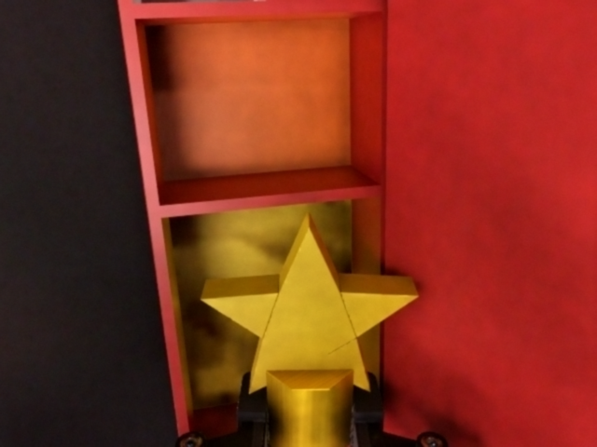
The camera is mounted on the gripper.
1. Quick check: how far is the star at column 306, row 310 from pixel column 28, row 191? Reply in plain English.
That's roughly 0.086 m.
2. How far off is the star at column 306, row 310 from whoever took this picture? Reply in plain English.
I'd say 0.127 m.
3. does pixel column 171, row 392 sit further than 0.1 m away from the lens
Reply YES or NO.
YES
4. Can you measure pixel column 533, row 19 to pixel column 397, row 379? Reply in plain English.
The distance is about 0.097 m.
